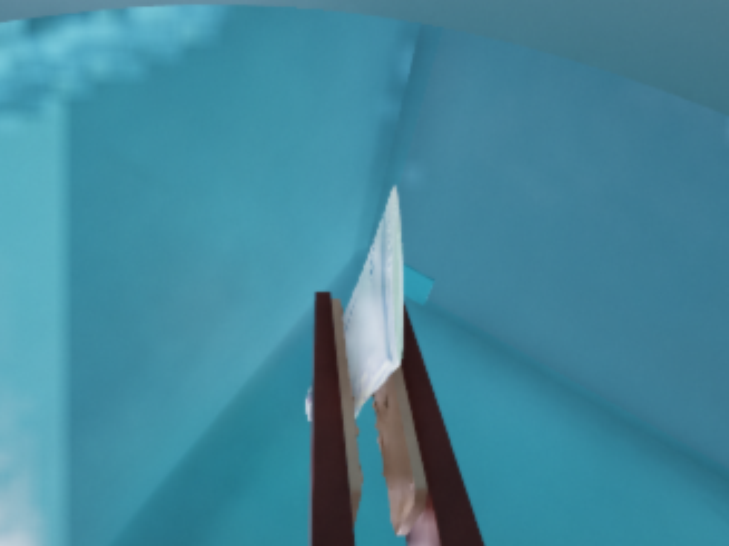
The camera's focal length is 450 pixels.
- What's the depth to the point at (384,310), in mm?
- The depth is 71 mm.
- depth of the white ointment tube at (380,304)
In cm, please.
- Roughly 7.4 cm from the viewpoint.
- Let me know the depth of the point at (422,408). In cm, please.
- It's 9.0 cm away.
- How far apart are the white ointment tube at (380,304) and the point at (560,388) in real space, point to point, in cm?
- They're about 15.5 cm apart.
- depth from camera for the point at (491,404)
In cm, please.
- 20.3 cm.
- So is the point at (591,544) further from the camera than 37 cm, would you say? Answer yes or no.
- no
